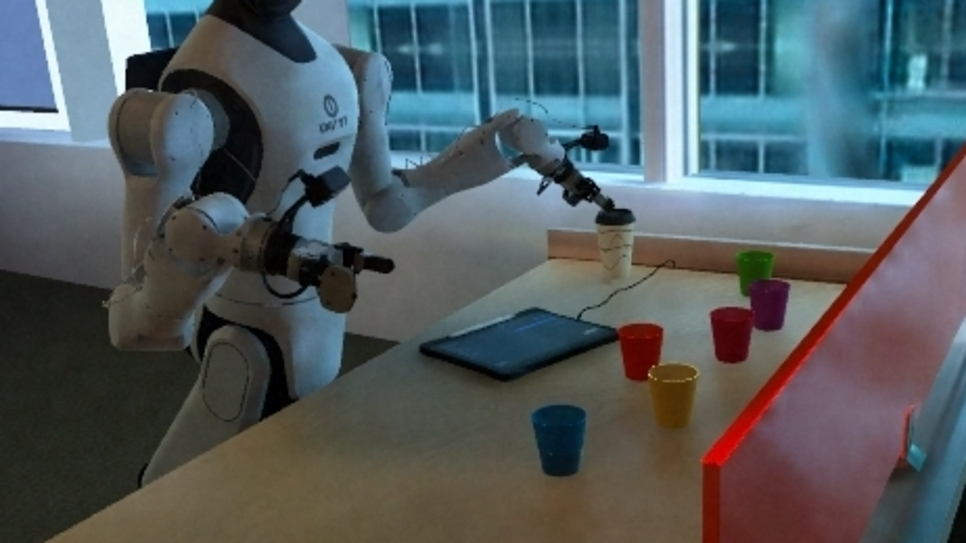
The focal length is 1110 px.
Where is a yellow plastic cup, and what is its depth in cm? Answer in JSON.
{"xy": [672, 393], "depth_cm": 169.5}
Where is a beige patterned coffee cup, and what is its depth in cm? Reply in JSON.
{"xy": [613, 249], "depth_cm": 249.4}
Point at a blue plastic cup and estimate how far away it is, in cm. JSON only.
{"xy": [565, 435], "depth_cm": 155.3}
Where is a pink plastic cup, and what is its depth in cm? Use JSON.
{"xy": [730, 335], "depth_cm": 195.6}
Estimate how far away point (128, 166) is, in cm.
167.2
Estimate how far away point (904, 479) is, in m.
1.421
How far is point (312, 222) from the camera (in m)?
1.912
